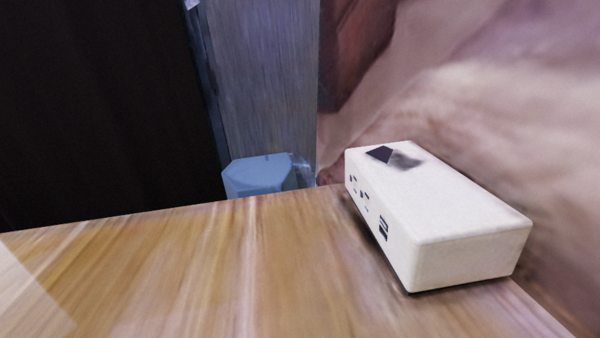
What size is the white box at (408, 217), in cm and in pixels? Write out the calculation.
Actual size ≈ 14.0 cm
Edges: (344, 175), (498, 277)
Apparent size = √((498 - 344)² + (277 - 175)²) = 185 px
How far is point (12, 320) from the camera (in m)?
0.17
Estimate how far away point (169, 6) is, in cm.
115.5
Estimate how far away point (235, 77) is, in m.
1.38
